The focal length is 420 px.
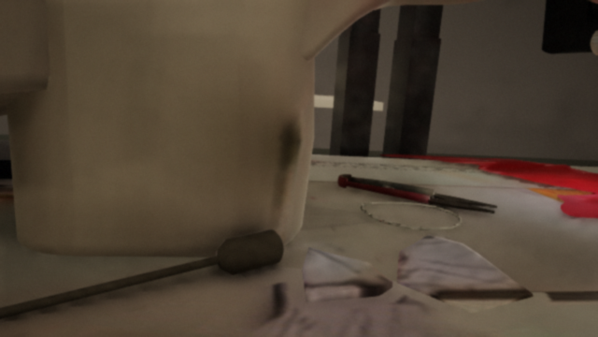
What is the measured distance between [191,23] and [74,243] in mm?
100

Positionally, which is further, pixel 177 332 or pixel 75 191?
pixel 75 191

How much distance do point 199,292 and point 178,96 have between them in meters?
0.074

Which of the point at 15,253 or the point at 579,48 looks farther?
the point at 579,48

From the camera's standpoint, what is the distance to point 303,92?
0.183 meters

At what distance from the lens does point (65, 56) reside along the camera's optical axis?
0.511ft

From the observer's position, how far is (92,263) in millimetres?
167

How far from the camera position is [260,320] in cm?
13.5

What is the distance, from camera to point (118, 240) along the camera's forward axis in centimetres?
17.3

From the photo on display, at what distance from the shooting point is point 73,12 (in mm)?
153

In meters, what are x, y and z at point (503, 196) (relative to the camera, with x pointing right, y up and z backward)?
(0.155, -0.021, -0.320)

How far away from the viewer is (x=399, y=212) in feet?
0.853

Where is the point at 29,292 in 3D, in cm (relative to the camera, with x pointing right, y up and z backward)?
(-9.1, -4.2, -14.2)

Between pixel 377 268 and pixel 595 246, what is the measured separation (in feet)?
0.432

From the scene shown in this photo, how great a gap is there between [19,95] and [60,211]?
0.047m

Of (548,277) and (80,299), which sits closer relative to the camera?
(80,299)

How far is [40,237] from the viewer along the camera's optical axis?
17.2 cm
